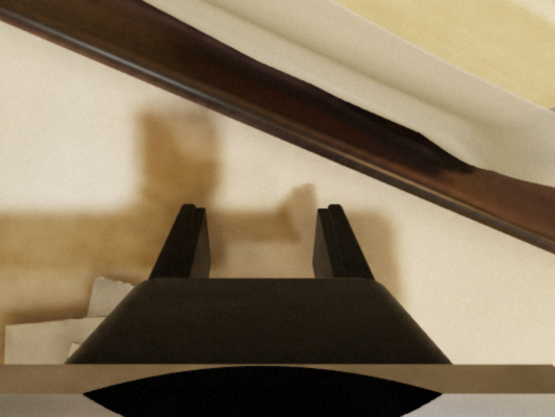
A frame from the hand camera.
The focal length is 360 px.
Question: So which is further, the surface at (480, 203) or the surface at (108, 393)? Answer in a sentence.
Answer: Between the surface at (108, 393) and the surface at (480, 203), the one that lies farther from the camera is the surface at (480, 203).

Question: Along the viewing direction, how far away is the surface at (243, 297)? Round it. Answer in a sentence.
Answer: Seen from the camera, the surface at (243, 297) lies at a depth of 1 inch.

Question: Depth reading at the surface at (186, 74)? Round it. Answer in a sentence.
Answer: Looking through the camera, the surface at (186, 74) is about 4 inches away.

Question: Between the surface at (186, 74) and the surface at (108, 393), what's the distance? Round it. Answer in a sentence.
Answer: The vector from the surface at (186, 74) to the surface at (108, 393) has a length of 4 inches.

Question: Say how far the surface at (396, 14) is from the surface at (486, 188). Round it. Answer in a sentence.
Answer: The Euclidean distance from the surface at (396, 14) to the surface at (486, 188) measures 3 inches.

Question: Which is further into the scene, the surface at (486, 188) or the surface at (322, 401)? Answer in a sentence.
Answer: Comparing the surface at (486, 188) with the surface at (322, 401), the object at greater depth is the surface at (486, 188).

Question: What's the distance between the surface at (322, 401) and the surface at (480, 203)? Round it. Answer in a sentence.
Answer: The Euclidean distance from the surface at (322, 401) to the surface at (480, 203) measures 4 inches.

